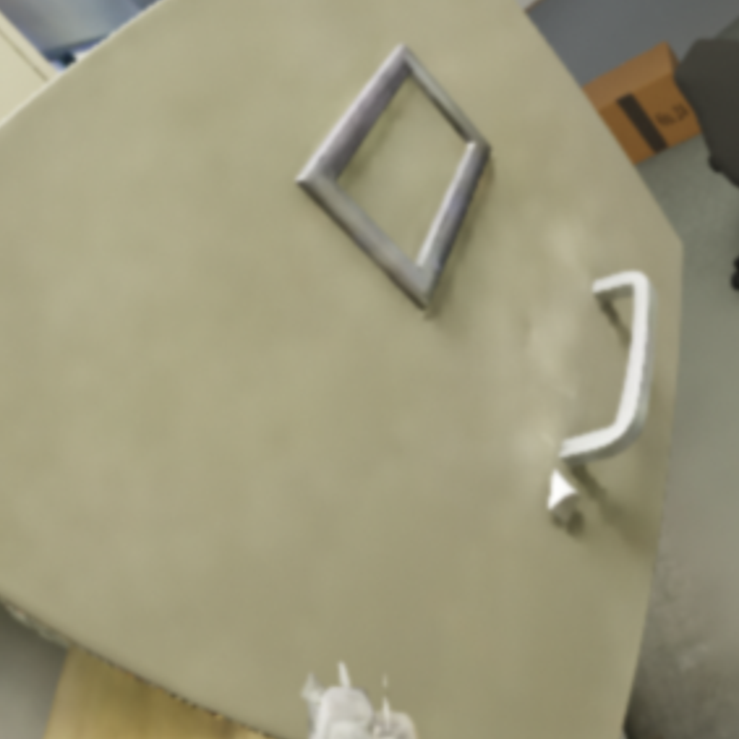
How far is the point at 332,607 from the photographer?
15.6 cm

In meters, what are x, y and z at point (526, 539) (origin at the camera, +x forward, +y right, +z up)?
(0.213, 0.053, -0.059)

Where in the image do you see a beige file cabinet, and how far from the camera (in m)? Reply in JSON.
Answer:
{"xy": [445, 395], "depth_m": 0.199}

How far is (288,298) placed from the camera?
166 millimetres

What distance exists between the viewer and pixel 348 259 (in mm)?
183

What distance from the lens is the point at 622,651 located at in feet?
0.800

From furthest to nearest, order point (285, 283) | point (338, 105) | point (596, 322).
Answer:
1. point (596, 322)
2. point (338, 105)
3. point (285, 283)

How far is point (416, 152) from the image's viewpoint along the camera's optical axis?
21.5 centimetres

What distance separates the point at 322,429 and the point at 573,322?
5.65 inches

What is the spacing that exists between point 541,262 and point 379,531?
0.459 ft

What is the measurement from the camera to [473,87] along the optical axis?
0.251 meters

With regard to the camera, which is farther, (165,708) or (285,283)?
(165,708)

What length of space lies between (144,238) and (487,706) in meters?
0.168

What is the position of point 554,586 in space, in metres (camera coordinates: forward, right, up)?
(0.219, 0.066, -0.080)

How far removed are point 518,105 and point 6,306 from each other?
0.240 metres

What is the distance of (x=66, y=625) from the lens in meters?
0.112

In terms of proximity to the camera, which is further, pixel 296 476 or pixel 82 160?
pixel 296 476

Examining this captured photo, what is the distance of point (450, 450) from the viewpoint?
196mm
